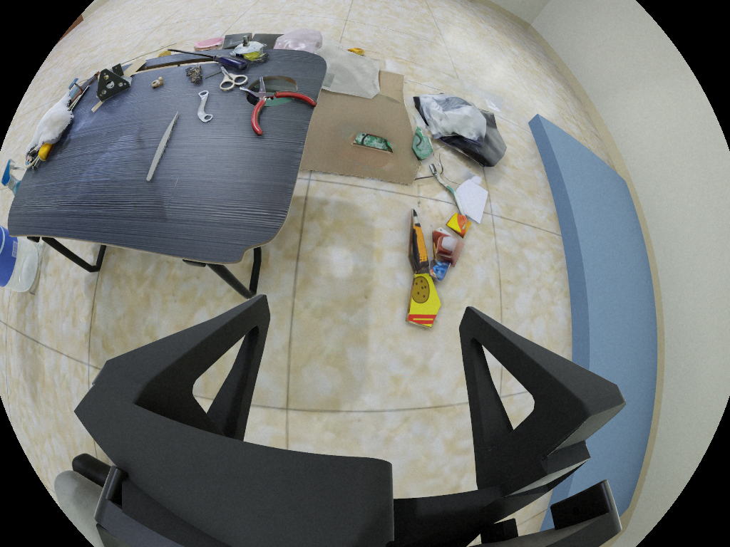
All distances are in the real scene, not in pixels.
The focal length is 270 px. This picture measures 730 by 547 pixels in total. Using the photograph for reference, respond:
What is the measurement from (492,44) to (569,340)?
174.9 cm

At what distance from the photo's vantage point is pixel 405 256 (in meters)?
0.567

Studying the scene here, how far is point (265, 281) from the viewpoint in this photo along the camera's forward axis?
487 millimetres

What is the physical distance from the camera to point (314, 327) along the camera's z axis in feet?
1.600

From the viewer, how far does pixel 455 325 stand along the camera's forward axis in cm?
55.6

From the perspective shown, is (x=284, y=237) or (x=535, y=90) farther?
(x=535, y=90)

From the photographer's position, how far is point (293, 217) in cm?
53.0

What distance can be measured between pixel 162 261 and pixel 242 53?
1.398 feet

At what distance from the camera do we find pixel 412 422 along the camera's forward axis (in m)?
0.483

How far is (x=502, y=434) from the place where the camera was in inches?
3.20

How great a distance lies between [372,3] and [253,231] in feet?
5.279

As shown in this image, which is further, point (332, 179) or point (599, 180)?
point (599, 180)

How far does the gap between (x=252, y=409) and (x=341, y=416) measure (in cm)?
17.1

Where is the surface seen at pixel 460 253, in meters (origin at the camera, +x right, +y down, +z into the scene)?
(0.229, -0.048, 0.604)

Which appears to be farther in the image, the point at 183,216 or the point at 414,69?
the point at 414,69

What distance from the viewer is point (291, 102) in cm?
30.2

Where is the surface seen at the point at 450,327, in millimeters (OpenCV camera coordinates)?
(188, 118, 552)

